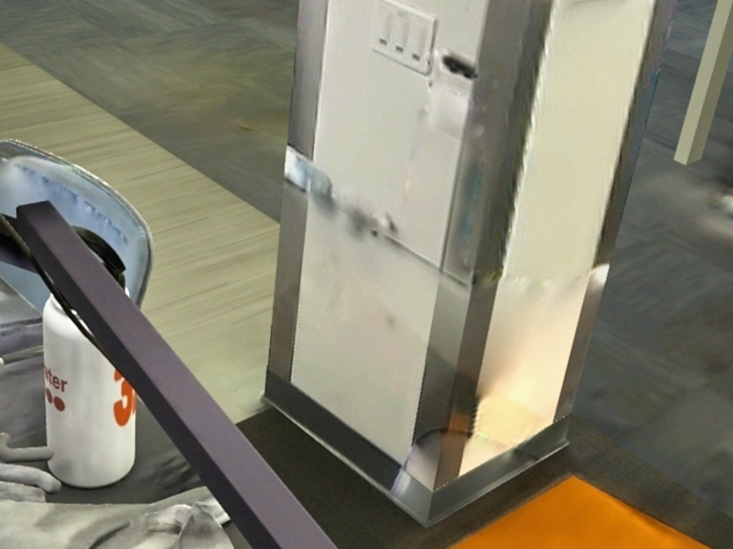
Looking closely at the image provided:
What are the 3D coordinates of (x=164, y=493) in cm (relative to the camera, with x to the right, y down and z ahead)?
(-21.3, 23.1, 120.6)

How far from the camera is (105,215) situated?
1.91m

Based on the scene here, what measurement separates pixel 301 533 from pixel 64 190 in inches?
63.48

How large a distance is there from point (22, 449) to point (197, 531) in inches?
7.61

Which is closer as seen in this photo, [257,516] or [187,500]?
[257,516]

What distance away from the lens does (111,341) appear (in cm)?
57.1

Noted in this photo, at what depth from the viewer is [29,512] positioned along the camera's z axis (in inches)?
40.75

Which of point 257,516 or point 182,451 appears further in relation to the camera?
point 182,451

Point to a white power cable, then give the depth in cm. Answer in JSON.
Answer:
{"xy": [2, 360], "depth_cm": 132.1}

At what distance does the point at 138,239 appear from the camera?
180.3cm

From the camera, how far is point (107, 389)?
1136 millimetres

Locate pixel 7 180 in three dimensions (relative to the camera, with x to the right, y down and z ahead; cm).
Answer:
(-63.6, -16.7, 202.3)

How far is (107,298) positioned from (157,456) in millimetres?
695

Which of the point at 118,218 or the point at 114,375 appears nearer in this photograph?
the point at 114,375

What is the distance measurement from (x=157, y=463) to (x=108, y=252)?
0.928 feet

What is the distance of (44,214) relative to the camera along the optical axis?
65.9cm

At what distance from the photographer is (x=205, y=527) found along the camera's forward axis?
3.638 ft

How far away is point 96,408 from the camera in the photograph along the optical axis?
3.747ft
